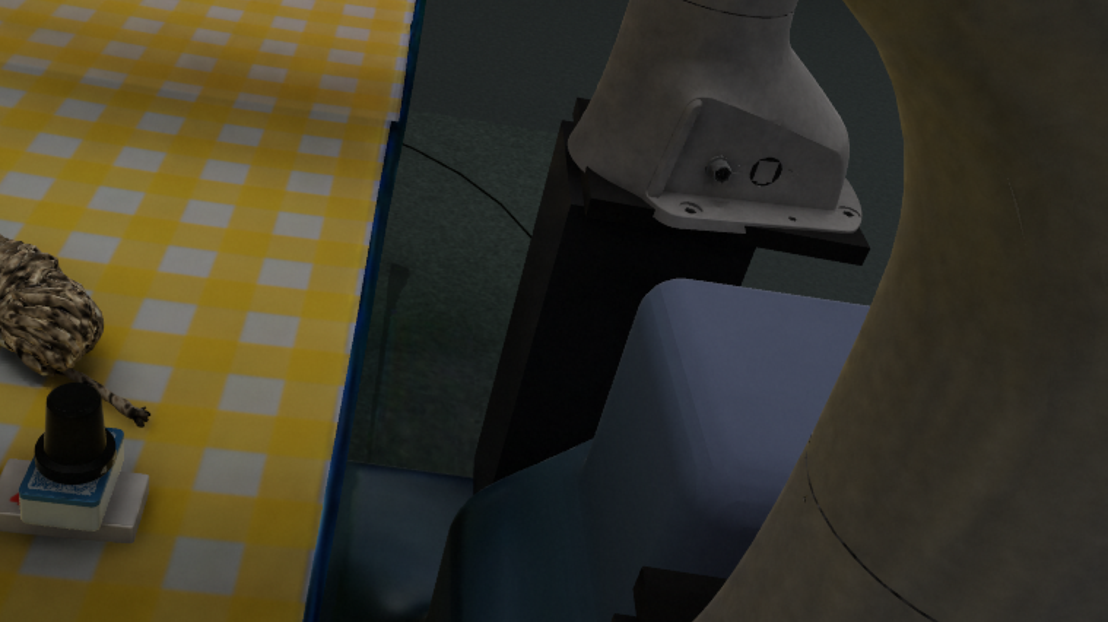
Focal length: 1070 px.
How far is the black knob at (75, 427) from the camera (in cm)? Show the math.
True size ≈ 4.0 cm
Edge pixels: (75, 382), (75, 484)
Size in the image = 484 - 382 = 102 px
Depth = focal length * true size / size in the image = 1070 * 4.0 / 102 = 42.0 cm
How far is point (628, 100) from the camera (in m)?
0.74
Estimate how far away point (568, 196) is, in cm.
77.4
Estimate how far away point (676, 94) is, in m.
0.72
